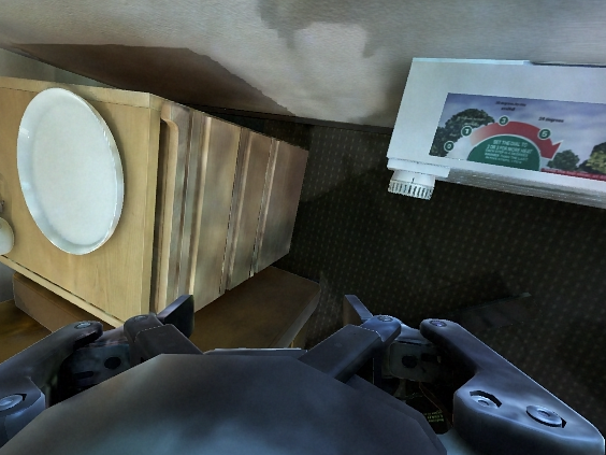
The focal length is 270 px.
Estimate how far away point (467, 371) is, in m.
0.076
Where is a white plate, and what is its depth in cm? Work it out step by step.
Position in the image: (59, 164)
Opposite edges: (53, 88), (86, 253)
Size in pixels = sqrt((86 - 53)^2 + (253 - 88)^2) = 168 px
Real size ≈ 26.5 cm
Depth = focal length * real size / size in pixels = 270 * 26.5 / 168 = 42.6 cm
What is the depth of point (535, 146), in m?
0.303
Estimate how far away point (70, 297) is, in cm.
52.1
